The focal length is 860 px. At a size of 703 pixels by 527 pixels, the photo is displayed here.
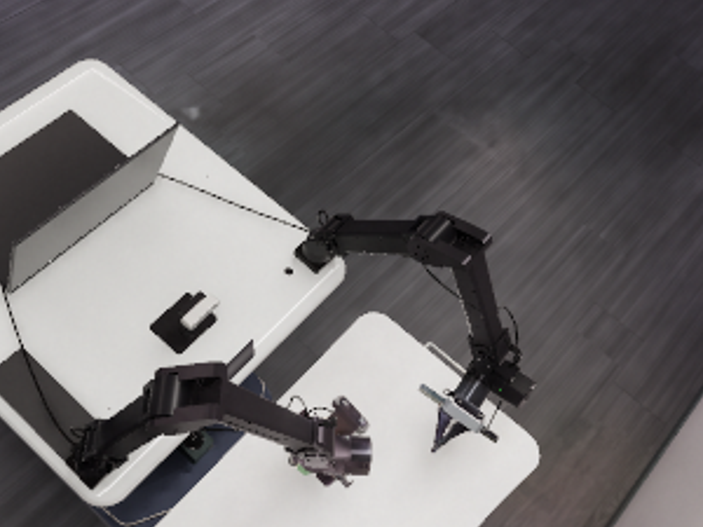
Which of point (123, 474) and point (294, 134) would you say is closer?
point (123, 474)

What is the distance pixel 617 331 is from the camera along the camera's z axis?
2769 mm

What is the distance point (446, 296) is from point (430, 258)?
1251 mm

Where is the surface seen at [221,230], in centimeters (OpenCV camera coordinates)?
(-27.3, -7.0, 177.0)

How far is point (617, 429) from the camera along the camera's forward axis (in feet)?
8.50

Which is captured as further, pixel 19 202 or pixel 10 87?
pixel 10 87

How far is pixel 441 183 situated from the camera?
292.5 centimetres

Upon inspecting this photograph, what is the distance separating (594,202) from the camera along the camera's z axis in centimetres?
302.3

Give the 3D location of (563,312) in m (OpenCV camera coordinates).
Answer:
(0.667, 0.153, 2.762)

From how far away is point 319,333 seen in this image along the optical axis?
2.54 metres

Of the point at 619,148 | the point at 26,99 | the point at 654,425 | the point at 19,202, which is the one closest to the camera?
the point at 19,202

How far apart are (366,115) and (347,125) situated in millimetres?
86

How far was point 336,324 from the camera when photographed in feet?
8.43

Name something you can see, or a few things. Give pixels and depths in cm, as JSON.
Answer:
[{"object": "black rectangular slab", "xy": [69, 160], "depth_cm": 175.5}]

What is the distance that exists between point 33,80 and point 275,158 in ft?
2.78

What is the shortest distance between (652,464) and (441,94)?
1448 millimetres

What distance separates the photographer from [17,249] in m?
1.40

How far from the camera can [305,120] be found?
294.3 centimetres
